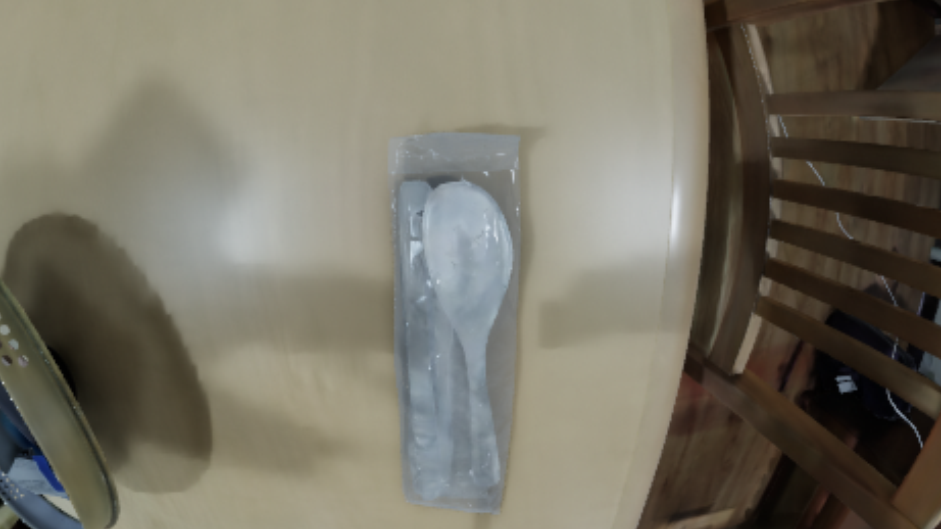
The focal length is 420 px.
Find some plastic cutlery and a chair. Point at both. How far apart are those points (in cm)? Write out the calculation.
Plastic cutlery: at (443, 385), depth ≈ 17.0 cm
Chair: at (737, 205), depth ≈ 42.1 cm
Gap across the image ≈ 35.5 cm
Depth gap = 42.1 − 17.0 = 25.1 cm
Distance = √(gap across the image² + depth gap²) = √(35.5² + 25.1²) = 43.5 cm
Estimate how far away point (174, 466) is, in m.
0.20
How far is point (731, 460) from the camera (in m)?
1.17
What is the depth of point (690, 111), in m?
0.15
